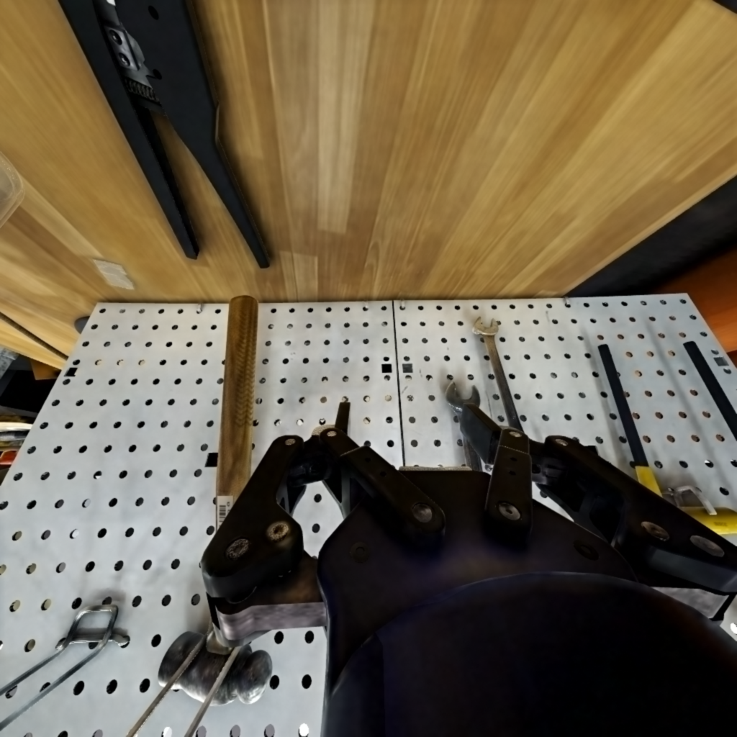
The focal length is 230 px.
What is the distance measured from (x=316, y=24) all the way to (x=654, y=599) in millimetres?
242

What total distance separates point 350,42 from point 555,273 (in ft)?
0.968

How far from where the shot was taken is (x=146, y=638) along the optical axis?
191mm

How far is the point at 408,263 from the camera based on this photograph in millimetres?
267

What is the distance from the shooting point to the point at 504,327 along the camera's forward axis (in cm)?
30.5

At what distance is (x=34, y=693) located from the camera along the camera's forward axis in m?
0.178

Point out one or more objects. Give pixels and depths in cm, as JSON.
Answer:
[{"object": "hammer", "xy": [239, 443], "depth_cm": 19.3}, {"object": "small wrench", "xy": [511, 409], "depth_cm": 23.7}]

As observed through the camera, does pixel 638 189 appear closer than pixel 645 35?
No

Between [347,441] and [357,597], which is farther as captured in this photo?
[347,441]

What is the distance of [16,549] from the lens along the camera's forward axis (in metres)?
0.211

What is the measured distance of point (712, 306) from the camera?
1.023 meters

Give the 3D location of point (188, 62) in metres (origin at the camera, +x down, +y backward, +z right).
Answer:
(-0.163, -0.123, -0.096)

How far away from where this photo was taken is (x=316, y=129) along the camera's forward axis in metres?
0.159

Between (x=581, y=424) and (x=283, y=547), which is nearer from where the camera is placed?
(x=283, y=547)

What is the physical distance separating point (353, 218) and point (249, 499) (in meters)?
0.235

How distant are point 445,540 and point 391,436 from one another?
0.190 m

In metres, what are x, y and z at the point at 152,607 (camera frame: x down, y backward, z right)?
(0.207, -0.198, -0.186)

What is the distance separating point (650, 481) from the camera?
21.7 cm
